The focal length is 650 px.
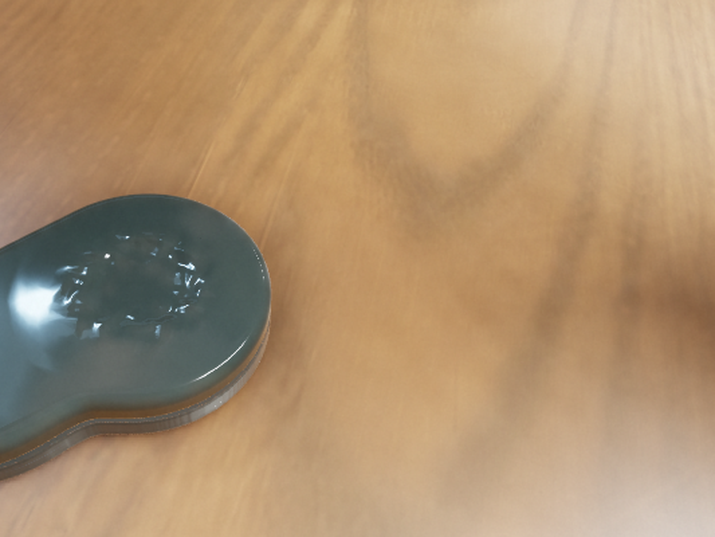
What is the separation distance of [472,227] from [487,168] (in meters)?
0.022

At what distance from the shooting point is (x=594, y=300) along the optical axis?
0.154 metres

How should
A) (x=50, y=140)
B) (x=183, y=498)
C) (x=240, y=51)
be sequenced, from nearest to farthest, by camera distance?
(x=183, y=498)
(x=50, y=140)
(x=240, y=51)

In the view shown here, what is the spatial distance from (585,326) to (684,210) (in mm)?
55

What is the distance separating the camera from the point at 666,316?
0.155 meters

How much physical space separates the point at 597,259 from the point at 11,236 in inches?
5.37

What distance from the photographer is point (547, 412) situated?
135mm

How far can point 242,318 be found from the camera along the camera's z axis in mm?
118

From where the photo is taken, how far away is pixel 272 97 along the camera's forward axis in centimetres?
17.8

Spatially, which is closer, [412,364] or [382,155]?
[412,364]

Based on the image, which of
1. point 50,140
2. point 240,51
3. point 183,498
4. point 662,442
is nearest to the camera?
point 183,498

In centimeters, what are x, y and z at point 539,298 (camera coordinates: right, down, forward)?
(4.3, 0.7, 15.2)

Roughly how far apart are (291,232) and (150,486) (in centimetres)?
6.4

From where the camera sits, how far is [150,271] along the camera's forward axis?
0.122 m

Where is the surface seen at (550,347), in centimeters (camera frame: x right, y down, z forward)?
(4.3, 1.7, 14.4)

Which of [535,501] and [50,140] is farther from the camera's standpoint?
[50,140]

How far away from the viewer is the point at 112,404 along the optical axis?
10.7 cm

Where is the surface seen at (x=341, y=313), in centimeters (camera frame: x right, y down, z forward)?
(-0.4, 1.0, 14.1)

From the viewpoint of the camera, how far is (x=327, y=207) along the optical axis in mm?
158

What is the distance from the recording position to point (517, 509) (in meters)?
0.122

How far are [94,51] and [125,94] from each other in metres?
0.020

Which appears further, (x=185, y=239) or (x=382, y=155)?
(x=382, y=155)
